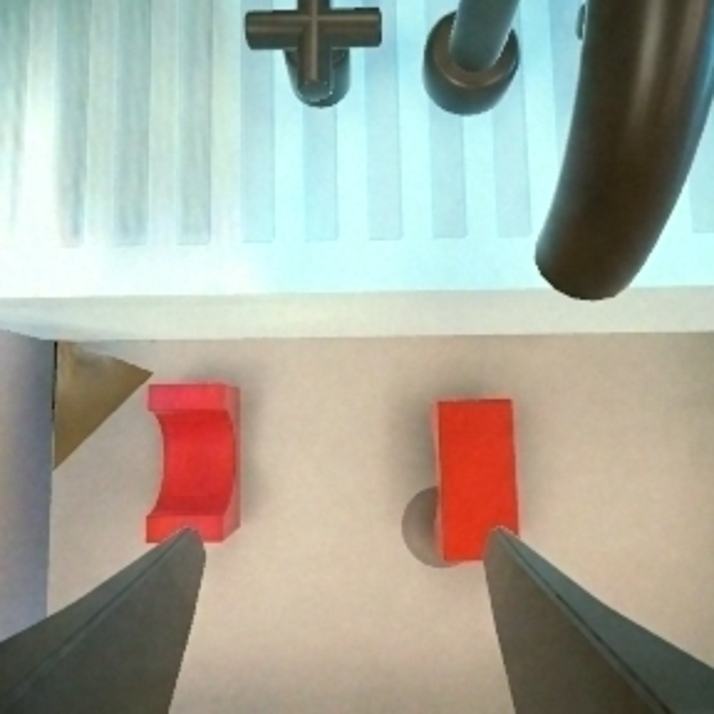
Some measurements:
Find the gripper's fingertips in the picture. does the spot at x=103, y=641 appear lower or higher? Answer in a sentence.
The spot at x=103, y=641 is lower in the picture.
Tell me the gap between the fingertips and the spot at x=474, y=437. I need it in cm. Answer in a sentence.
The distance separating the spot at x=474, y=437 from the fingertips is 11.0 cm.
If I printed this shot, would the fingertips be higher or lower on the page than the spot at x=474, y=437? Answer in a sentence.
The fingertips are lower in the shot.
